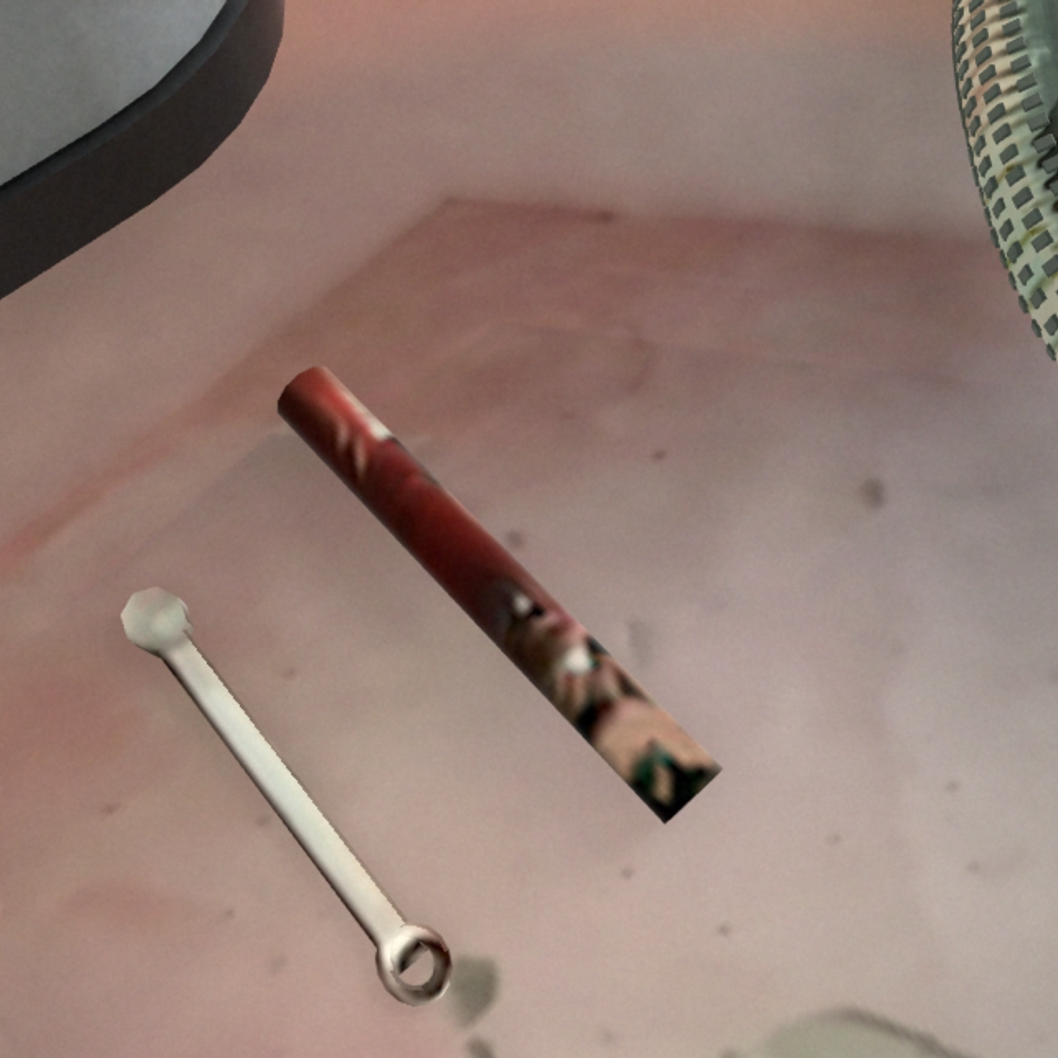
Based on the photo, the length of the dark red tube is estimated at two hundred thirty-two millimetres.
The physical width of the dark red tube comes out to twenty-nine millimetres.
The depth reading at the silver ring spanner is four hundred seven millimetres.
